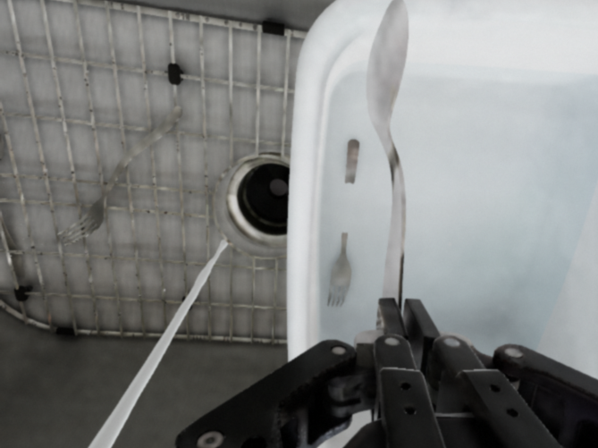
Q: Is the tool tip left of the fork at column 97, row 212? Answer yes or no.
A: No
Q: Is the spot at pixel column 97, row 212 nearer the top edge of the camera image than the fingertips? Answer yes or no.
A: Yes.
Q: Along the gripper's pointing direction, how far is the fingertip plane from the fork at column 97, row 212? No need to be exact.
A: Approx. 10 inches.
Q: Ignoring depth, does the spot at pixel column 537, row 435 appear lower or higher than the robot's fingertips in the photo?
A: Lower.
